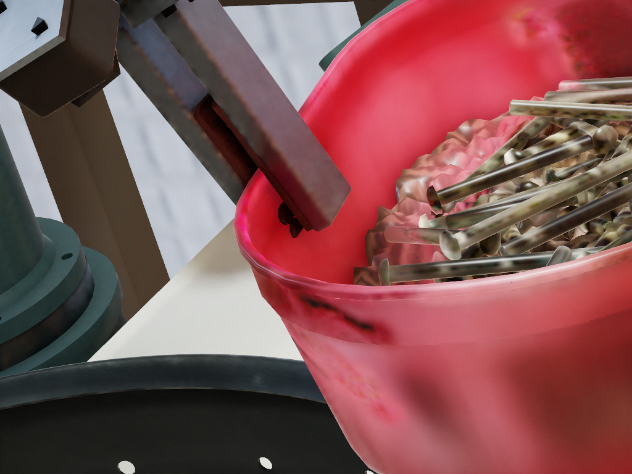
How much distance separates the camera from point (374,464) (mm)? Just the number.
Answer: 543
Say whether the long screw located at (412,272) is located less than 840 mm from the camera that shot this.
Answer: yes
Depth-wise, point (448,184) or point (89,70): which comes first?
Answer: point (89,70)
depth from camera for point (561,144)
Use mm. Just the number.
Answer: 600
